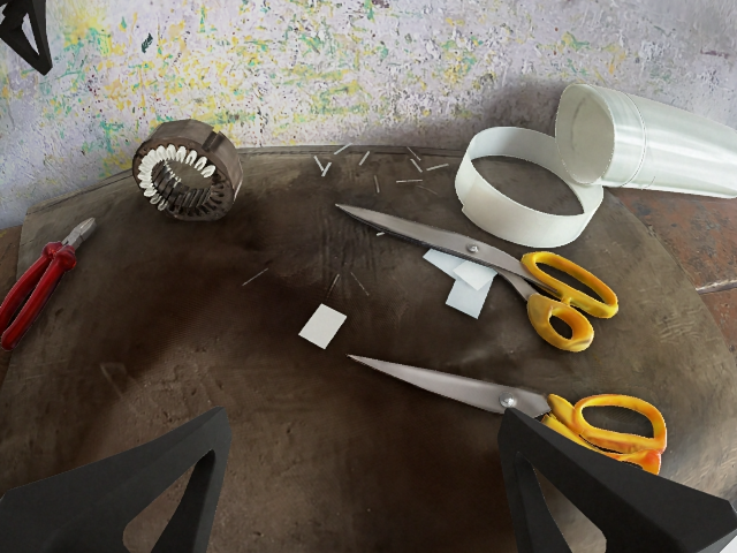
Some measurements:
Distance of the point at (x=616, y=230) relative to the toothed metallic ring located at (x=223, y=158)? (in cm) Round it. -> 39
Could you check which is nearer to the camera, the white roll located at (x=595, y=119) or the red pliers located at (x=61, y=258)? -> red pliers
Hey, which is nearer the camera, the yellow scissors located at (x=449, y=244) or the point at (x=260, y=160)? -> yellow scissors located at (x=449, y=244)
